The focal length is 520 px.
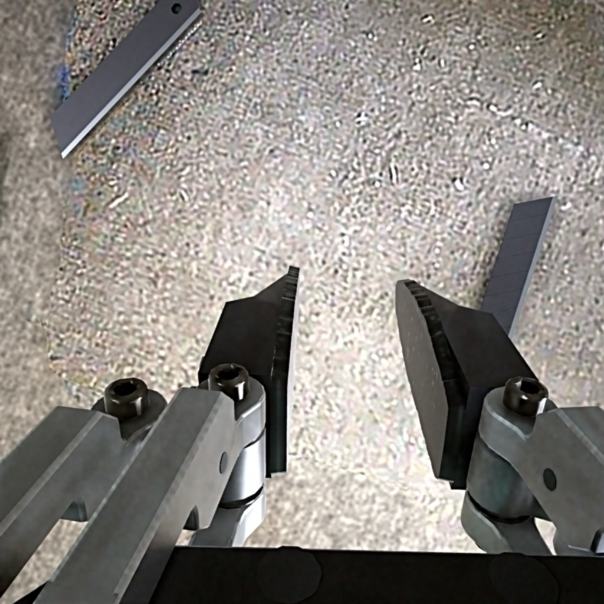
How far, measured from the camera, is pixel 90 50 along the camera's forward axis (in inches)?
9.72

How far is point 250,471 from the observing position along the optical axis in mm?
74

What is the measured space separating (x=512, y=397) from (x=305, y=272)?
0.590 feet

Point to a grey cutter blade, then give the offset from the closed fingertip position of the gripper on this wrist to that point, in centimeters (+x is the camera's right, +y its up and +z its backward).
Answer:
(509, 305), offset (8.4, -0.6, -10.4)

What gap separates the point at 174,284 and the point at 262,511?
0.180 metres

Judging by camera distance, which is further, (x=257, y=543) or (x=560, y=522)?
(x=257, y=543)

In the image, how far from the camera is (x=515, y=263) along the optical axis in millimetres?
240

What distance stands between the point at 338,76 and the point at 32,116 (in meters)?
0.147

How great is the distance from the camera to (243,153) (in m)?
0.245

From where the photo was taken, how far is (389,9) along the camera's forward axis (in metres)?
0.245

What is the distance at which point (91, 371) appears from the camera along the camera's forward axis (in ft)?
0.807

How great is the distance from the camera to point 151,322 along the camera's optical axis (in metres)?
0.246

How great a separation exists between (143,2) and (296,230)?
0.130 meters

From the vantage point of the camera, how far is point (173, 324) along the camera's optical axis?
0.805ft

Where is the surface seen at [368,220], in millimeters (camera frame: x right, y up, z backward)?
(31, 38, -244)

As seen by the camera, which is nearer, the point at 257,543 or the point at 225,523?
the point at 225,523

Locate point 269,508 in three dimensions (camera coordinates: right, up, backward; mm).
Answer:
(-15, -97, -244)

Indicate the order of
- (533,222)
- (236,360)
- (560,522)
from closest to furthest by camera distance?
(560,522) → (236,360) → (533,222)
